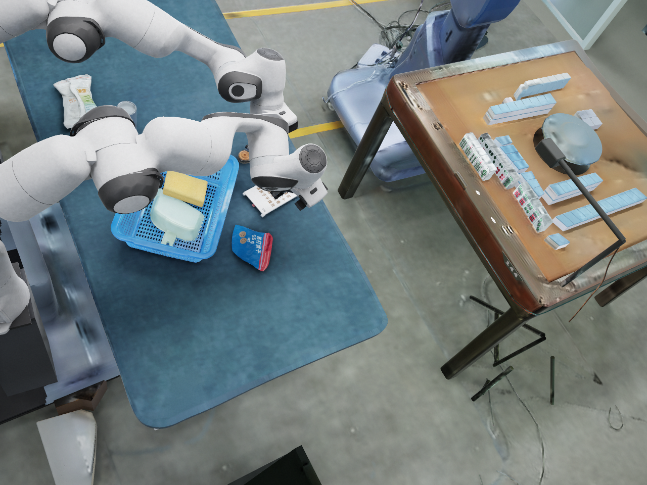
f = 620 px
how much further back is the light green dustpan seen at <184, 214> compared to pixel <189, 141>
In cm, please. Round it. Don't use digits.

fifty-one centimetres

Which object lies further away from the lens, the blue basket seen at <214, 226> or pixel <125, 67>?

pixel <125, 67>

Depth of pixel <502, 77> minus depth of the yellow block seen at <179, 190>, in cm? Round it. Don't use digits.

sixty-six centimetres

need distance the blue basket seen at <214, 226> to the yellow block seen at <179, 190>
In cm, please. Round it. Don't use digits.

sixteen centimetres

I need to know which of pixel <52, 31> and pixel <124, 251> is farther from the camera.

pixel <124, 251>

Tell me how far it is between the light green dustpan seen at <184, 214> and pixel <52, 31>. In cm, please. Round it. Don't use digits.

fifty-six centimetres

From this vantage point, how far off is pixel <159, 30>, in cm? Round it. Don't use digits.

one hundred forty-one centimetres

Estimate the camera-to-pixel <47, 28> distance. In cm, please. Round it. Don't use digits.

one hundred thirty-three centimetres

